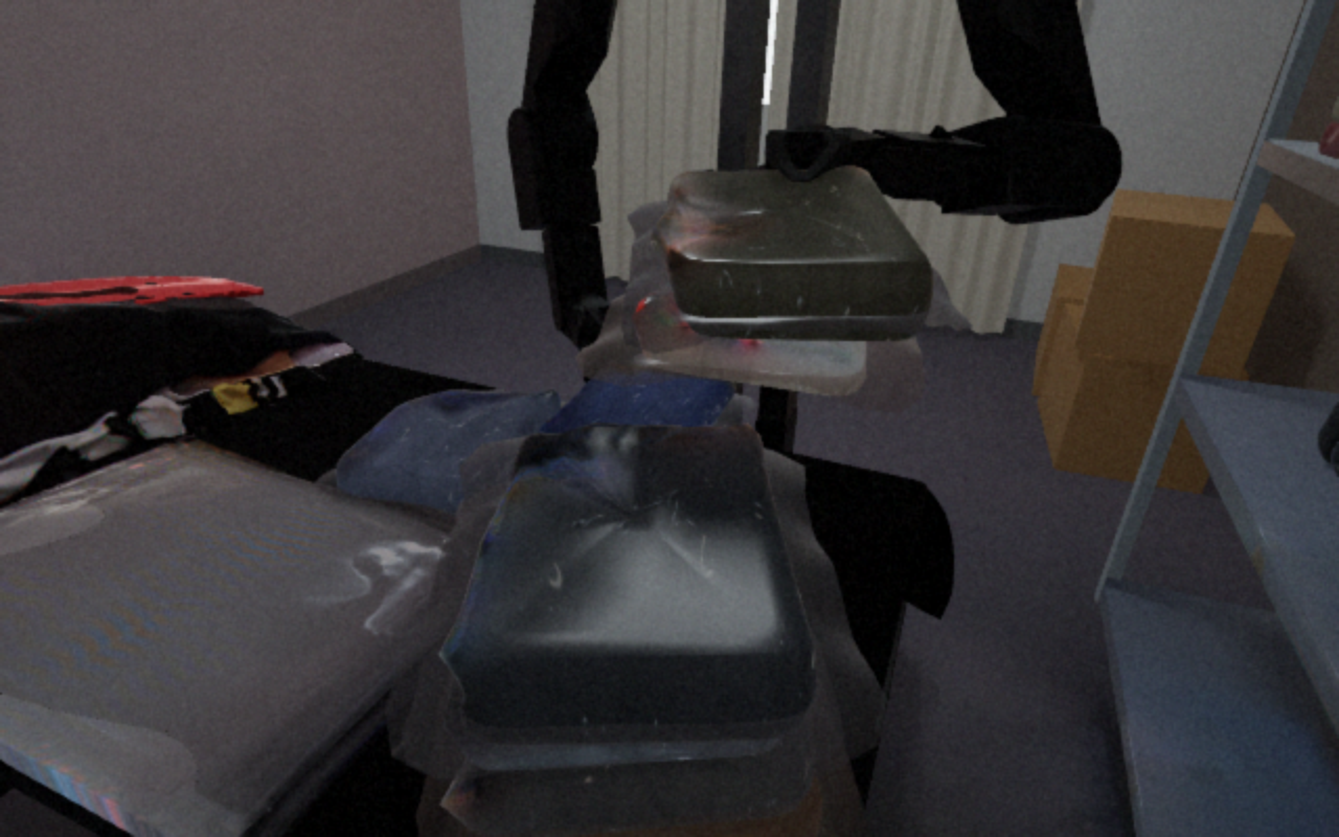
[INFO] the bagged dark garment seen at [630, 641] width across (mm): 201
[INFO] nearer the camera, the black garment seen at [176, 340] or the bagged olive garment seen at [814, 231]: bagged olive garment
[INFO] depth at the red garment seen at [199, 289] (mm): 1026
